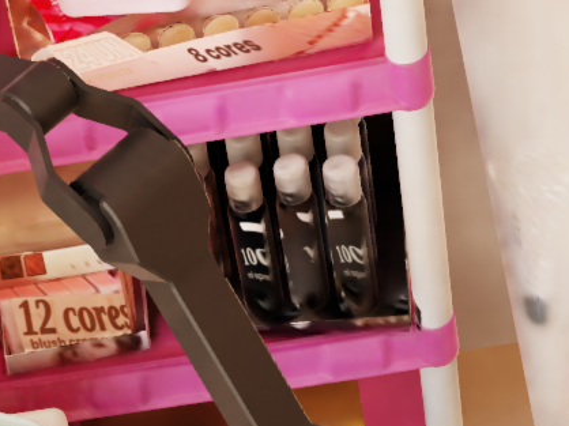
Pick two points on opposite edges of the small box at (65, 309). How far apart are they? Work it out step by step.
Real span: about 10.5 cm
Endpoints: (2, 321), (127, 299)
Span in pixels = sqrt((127 - 2)^2 + (321 - 299)^2) = 127 px
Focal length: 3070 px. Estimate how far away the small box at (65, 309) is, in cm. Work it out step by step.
Depth = focal length * real span / span in pixels = 3070 * 10.5 / 127 = 253.8 cm
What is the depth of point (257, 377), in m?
2.018
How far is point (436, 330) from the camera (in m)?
2.531
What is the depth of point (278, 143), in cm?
249.4
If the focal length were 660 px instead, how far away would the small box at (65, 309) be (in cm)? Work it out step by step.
Depth = focal length * real span / span in pixels = 660 * 10.5 / 127 = 54.6 cm
